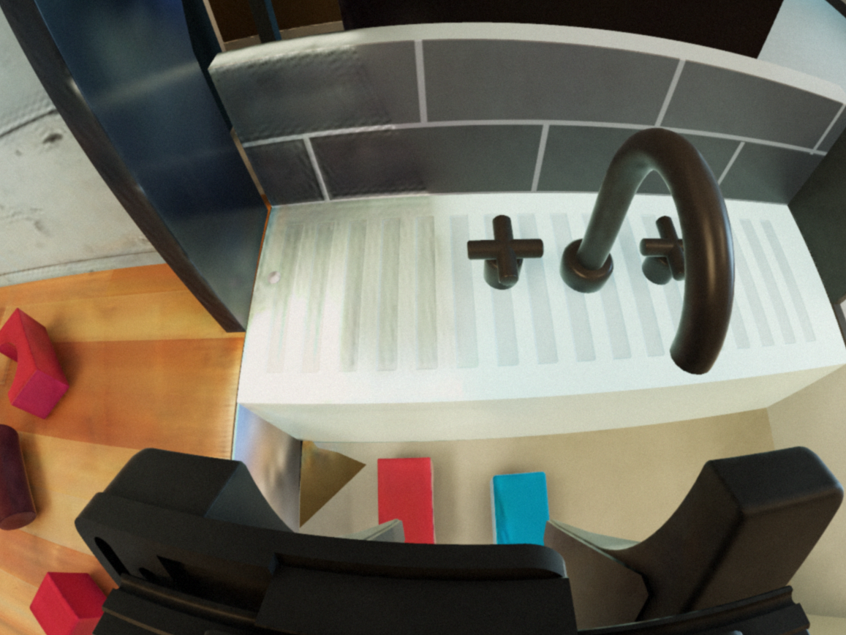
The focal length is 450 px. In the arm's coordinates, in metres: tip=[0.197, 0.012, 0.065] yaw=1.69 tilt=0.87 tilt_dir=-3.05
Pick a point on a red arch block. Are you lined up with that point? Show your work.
Red arch block: pixel (27, 340)
Going straight down, the gripper lands at: (467, 527)
Offset right in the image ≈ -0.249 m
Offset up in the image ≈ 0.062 m
Image right, in the arm's axes = (cos(yaw), sin(yaw)) = (cos(1.69), sin(1.69)) = (-0.119, 0.993)
Image up, in the arm's axes = (-sin(yaw), cos(yaw)) = (-0.993, -0.119)
Move = offset right * image right + offset up * image up = -0.249 * (-0.119, 0.993) + 0.062 * (-0.993, -0.119) = (-0.032, -0.255) m
Goal = tip + move = (0.197, 0.012) + (-0.032, -0.255) = (0.165, -0.243) m
Distance to move = sqrt((-0.032)^2 + (-0.255)^2) = 0.257 m
Lined up (within 0.02 m)? 0.257 >= 0.02, so no
